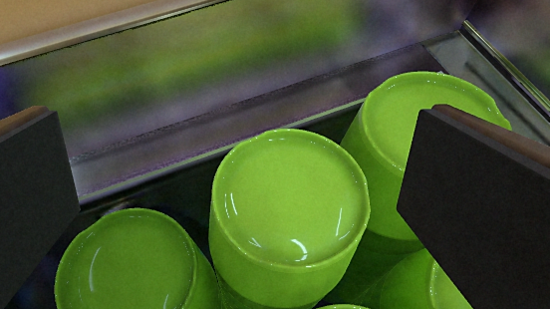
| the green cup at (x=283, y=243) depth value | 19.9 centimetres |
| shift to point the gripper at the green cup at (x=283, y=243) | 2.6 centimetres right, then 8.1 centimetres down |
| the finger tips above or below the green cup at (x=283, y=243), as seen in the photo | Above |
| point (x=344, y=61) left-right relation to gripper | Right |
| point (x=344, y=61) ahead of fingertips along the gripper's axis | 22.5 centimetres |
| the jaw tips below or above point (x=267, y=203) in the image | Above |
